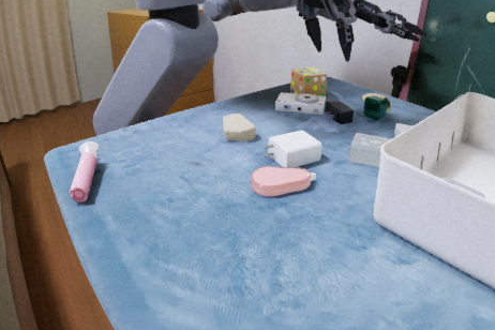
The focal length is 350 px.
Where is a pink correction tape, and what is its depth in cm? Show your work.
Position in the image: (299, 181)
Opposite edges: (250, 180), (311, 180)
Size in pixels = 311 - 250 = 61 px
True size: about 7.4 cm
Depth = focal length * true size / size in pixels = 350 * 7.4 / 61 = 42.5 cm
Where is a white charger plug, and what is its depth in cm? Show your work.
Position in the image: (288, 151)
Opposite edges: (268, 148), (321, 148)
Size in pixels = 321 - 268 = 53 px
True size: about 7.4 cm
Depth = focal length * true size / size in pixels = 350 * 7.4 / 53 = 48.9 cm
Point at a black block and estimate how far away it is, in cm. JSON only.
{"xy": [332, 108], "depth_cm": 61.7}
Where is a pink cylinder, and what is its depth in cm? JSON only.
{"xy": [75, 191], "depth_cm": 39.1}
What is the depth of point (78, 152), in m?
0.519
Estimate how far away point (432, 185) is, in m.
0.283
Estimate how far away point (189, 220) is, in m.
0.376
